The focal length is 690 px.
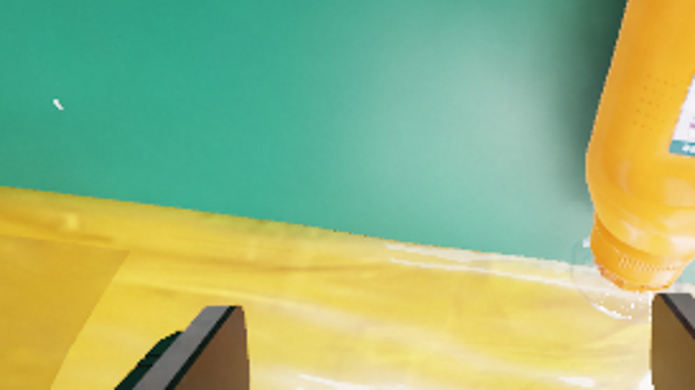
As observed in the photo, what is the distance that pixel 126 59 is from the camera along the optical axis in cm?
33.6

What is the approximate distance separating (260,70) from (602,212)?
0.177 meters

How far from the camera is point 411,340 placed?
446 mm

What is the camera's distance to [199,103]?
34.8 centimetres

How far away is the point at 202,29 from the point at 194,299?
0.173 m

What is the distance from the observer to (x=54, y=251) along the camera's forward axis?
402 millimetres

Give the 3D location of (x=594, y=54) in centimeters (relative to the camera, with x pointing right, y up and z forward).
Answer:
(12.1, 6.8, 31.8)

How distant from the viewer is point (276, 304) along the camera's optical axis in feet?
1.409

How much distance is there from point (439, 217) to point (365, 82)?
0.095m

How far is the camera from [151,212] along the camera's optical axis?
1.283ft

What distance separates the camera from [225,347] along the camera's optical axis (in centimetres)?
13.8

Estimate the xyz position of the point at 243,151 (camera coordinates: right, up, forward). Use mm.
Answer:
(-51, 23, 365)

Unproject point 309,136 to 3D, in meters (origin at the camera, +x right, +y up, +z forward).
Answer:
(-0.018, 0.030, 0.357)

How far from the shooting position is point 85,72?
341 millimetres

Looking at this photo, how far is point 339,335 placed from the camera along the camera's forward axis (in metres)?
0.445
